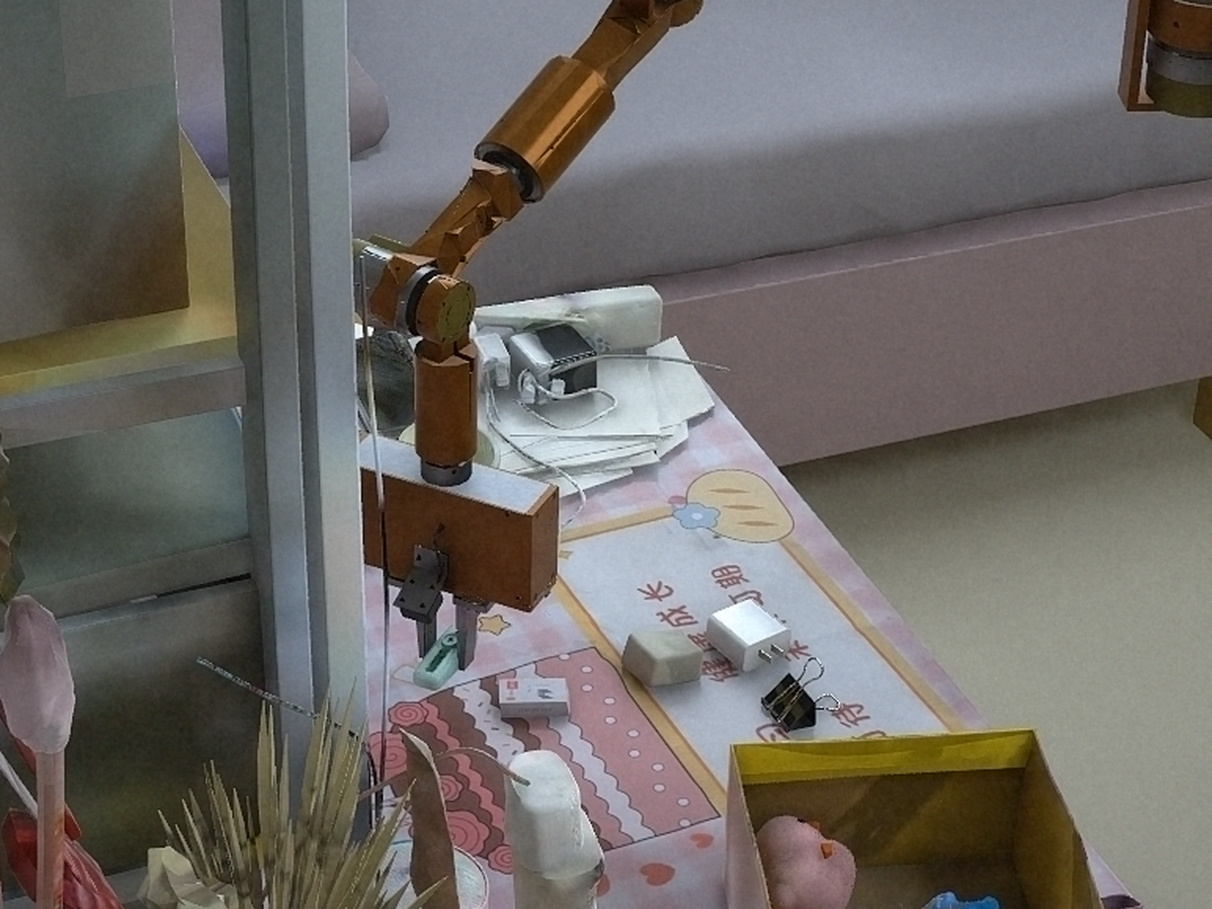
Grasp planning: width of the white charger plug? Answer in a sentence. The real-world width of the white charger plug is close to 0.2 ft.
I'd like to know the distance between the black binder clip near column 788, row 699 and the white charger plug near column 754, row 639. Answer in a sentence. The distance separating the black binder clip near column 788, row 699 and the white charger plug near column 754, row 639 is roughly 0.2 ft.
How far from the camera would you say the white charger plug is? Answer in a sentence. The distance between the camera and the white charger plug comes out to 6.8 ft.
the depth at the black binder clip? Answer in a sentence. The black binder clip appears at a camera distance of 6.7 ft.
